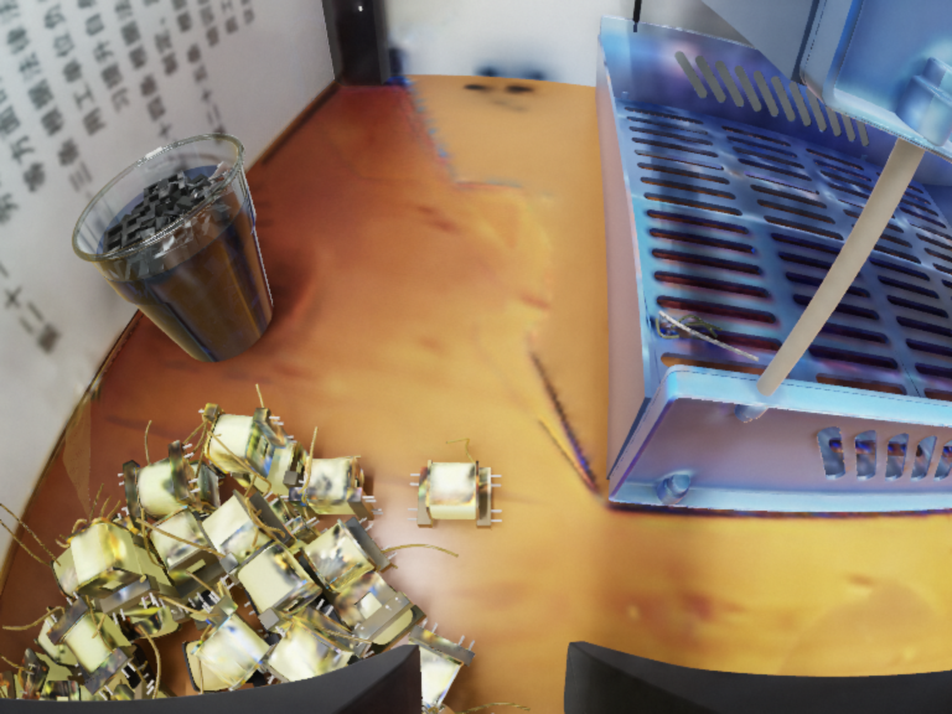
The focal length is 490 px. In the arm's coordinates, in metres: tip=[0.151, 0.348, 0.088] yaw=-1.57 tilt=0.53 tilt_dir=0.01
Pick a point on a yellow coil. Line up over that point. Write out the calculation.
Yellow coil: at (435, 489)
Where the gripper would land: (489, 668)
Gap right in the picture: about -0.014 m
Gap up in the picture: about 0.045 m
Picture right, in the arm's axes = (cos(yaw), sin(yaw)) = (cos(-1.57), sin(-1.57)) = (0.001, -1.000)
Picture up, in the arm's axes = (-sin(yaw), cos(yaw)) = (1.000, 0.001)
Move = gap right * picture right + gap up * picture up = -0.014 * (0.001, -1.000) + 0.045 * (1.000, 0.001) = (0.045, 0.014) m
Target = tip + move = (0.151, 0.348) + (0.045, 0.014) = (0.196, 0.362) m
Distance to move = sqrt(0.045^2 + 0.014^2) = 0.047 m
Lined up before the move (within 0.02 m)? 0.047 >= 0.02, so no
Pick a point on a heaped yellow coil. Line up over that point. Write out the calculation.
Heaped yellow coil: at (94, 656)
Where the gripper would land: (489, 668)
Gap right in the picture: about -0.096 m
Gap up in the picture: about -0.012 m, after correcting for the viewing angle (in raw pixels, the point is above the landing spot)
Picture right, in the arm's axes = (cos(yaw), sin(yaw)) = (cos(-1.57), sin(-1.57)) = (0.001, -1.000)
Picture up, in the arm's axes = (-sin(yaw), cos(yaw)) = (1.000, 0.001)
Move = gap right * picture right + gap up * picture up = -0.096 * (0.001, -1.000) + (-0.012) * (1.000, 0.001) = (-0.012, 0.096) m
Target = tip + move = (0.151, 0.348) + (-0.012, 0.096) = (0.139, 0.444) m
Distance to move = sqrt((-0.012)^2 + 0.096^2) = 0.097 m
Lined up before the move (within 0.02 m)? 0.097 >= 0.02, so no
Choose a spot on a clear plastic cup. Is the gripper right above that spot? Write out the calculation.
Clear plastic cup: at (227, 317)
Where the gripper would land: (489, 668)
Gap right in the picture: about -0.085 m
Gap up in the picture: about 0.097 m
Picture right, in the arm's axes = (cos(yaw), sin(yaw)) = (cos(-1.57), sin(-1.57)) = (0.001, -1.000)
Picture up, in the arm's axes = (-sin(yaw), cos(yaw)) = (1.000, 0.001)
Move = gap right * picture right + gap up * picture up = -0.085 * (0.001, -1.000) + 0.097 * (1.000, 0.001) = (0.097, 0.085) m
Target = tip + move = (0.151, 0.348) + (0.097, 0.085) = (0.248, 0.433) m
Distance to move = sqrt(0.097^2 + 0.085^2) = 0.129 m
Lined up (within 0.02 m)? 0.129 >= 0.02, so no
